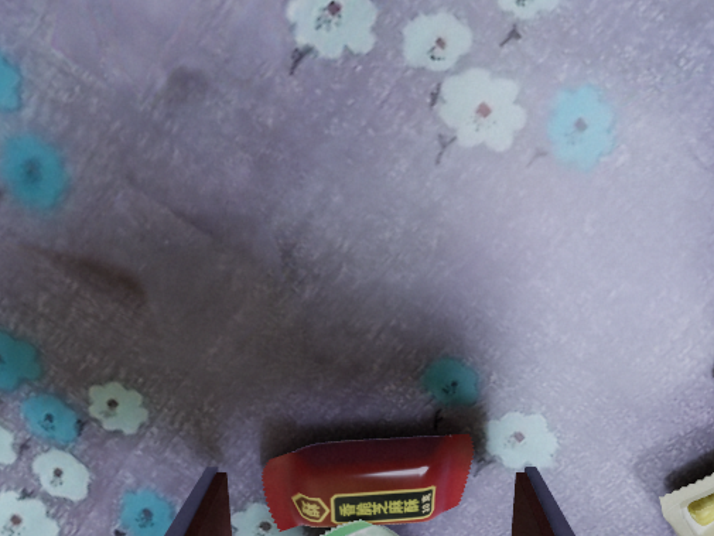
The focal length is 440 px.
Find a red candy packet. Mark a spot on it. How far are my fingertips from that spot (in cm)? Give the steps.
Where the fingertips would meet: pixel (371, 504), depth ~ 13.3 cm
Red candy packet: pixel (407, 470), depth ~ 14.1 cm
Ahead = object depth - fingertip depth = 14.1 - 13.3 = 0.8 cm
Right of the fingertips ~ 1.1 cm
Down from the fingertips ~ -0.6 cm
Total distance = sqrt(ahead**2 + right**2 + down**2) = sqrt(0.8**2 + 1.1**2 + (-0.6)**2) = 1.5 cm
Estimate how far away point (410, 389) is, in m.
0.153
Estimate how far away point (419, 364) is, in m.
0.151
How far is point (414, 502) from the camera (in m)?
0.143
